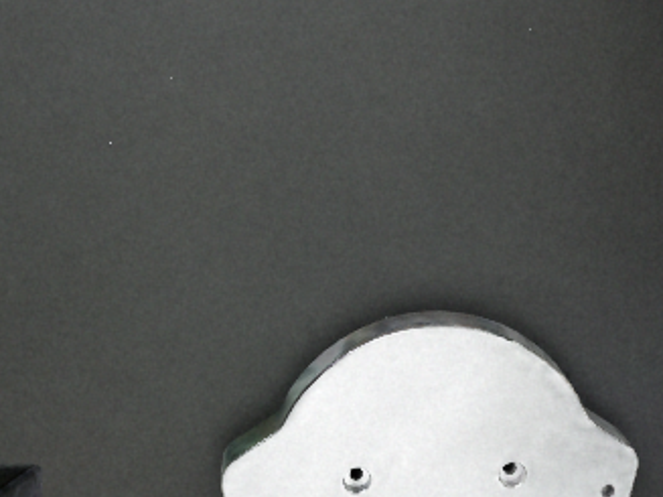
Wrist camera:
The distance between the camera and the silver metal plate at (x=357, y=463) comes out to 48.5 cm.
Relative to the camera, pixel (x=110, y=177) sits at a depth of 46.5 cm.
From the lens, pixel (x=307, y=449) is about 48.2 cm away.
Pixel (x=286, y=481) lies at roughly 48.5 cm from the camera.
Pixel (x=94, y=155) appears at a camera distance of 46.2 cm.
